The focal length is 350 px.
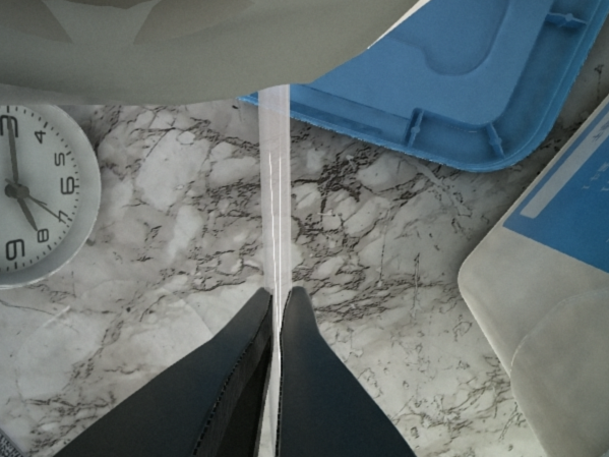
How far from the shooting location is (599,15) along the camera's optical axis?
17.9 cm

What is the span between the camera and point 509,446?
0.836 feet

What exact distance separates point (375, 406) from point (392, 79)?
0.191 meters

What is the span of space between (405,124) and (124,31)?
8.27 inches

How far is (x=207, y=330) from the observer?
260 millimetres

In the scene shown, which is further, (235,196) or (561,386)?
(235,196)

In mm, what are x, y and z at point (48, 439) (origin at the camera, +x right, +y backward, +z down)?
(-215, -298, 177)

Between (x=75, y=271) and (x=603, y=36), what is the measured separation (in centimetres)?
36.8

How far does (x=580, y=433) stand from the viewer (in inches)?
3.52

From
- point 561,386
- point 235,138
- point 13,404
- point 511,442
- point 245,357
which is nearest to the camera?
point 245,357

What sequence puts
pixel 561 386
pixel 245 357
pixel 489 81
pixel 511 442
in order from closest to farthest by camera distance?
pixel 245 357 → pixel 561 386 → pixel 489 81 → pixel 511 442

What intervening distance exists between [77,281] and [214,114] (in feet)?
0.528

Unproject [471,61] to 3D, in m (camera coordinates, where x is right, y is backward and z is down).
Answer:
(0.094, -0.198, -0.094)

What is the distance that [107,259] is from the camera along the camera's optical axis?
0.256 meters

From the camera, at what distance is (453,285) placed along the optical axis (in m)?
0.234

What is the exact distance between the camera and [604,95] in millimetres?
201

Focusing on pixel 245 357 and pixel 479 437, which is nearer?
pixel 245 357

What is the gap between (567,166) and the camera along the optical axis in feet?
0.592

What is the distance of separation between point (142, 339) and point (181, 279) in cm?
6.0

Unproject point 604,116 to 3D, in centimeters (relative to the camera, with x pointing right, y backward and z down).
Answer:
(15.5, -18.0, -5.8)

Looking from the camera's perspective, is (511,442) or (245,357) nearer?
(245,357)

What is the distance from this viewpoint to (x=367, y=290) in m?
0.241

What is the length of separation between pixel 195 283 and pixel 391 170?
15.6 centimetres
